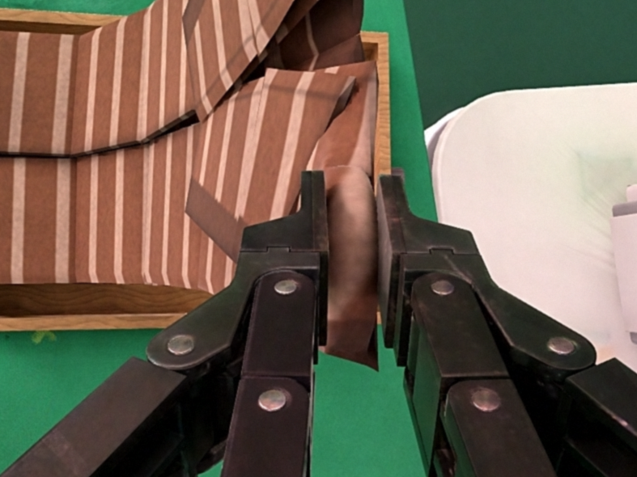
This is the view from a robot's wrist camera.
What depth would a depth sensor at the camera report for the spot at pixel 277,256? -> The depth is 128 millimetres.
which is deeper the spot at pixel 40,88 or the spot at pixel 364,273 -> Farther: the spot at pixel 40,88
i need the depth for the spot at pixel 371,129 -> The spot at pixel 371,129 sits about 183 millimetres away.
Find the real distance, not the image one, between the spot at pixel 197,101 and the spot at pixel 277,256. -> ~183 millimetres
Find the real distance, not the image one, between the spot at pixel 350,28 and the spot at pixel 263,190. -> Approximately 58 millimetres.
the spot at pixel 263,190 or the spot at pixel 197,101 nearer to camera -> It looks like the spot at pixel 263,190 is nearer.
